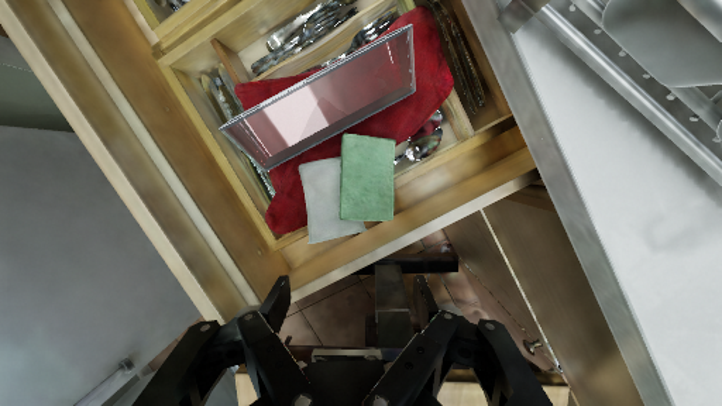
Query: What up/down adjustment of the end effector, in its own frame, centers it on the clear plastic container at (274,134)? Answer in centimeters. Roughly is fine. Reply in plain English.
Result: In the tool frame, the vertical correction needed to align with the clear plastic container at (274,134) is 10 cm up.
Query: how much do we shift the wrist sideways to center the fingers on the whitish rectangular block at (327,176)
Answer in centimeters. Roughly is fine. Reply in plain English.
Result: I need to move sideways to line up with the whitish rectangular block at (327,176), and the move is 4 cm to the left.
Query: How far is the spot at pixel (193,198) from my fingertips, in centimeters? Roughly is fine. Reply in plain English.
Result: Straight-line range from the fingertips to the spot at pixel (193,198): 23 cm.
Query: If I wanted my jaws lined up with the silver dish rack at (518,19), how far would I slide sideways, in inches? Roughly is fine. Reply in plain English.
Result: Compared with the fingertips, the silver dish rack at (518,19) sits off to the side by 4 in to the right.
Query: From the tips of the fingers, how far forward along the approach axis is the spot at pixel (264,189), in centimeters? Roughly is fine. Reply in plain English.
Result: For the fingertips to be even with the spot at pixel (264,189), the arm must advance 19 cm.
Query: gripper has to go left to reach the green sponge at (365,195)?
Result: Nope.
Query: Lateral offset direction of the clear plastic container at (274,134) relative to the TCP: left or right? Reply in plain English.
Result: To bring the tool in line with the clear plastic container at (274,134), nudge it left.
